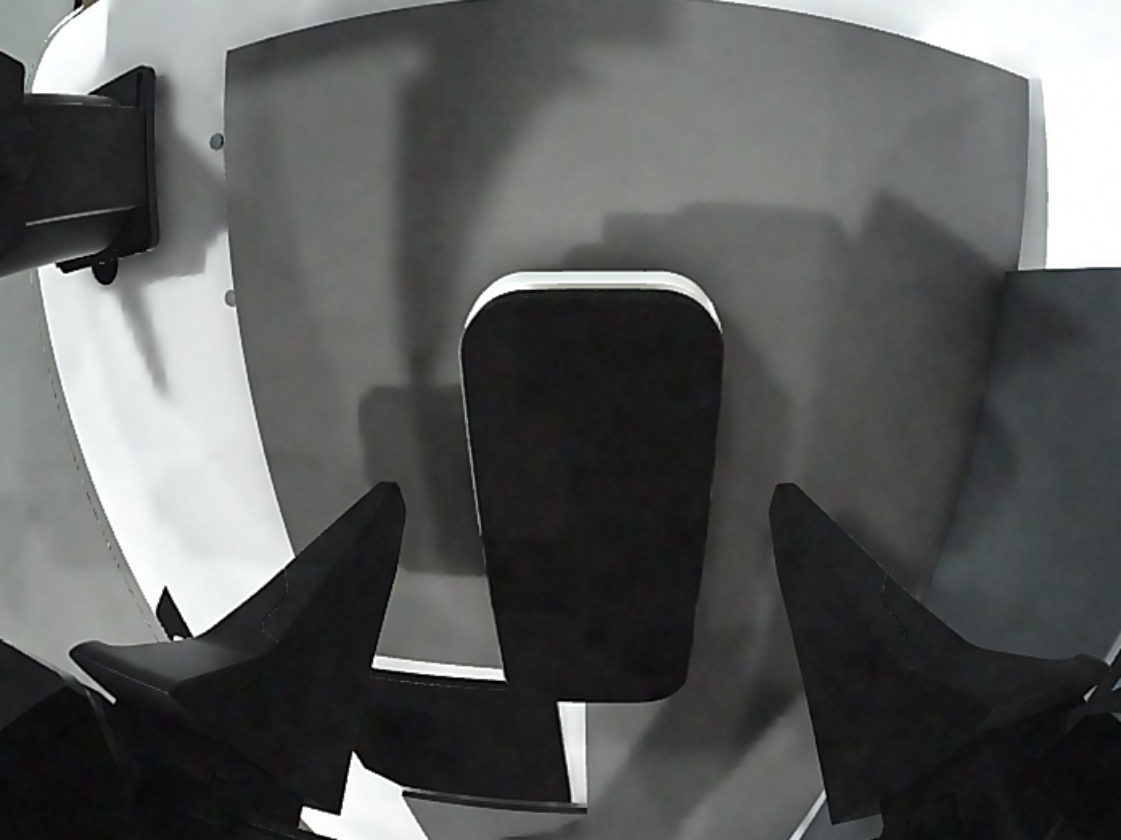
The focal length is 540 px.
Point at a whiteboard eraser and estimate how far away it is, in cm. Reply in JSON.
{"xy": [562, 407], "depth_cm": 11.5}
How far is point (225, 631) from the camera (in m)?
0.069
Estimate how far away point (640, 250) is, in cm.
13.3
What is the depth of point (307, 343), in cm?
14.2
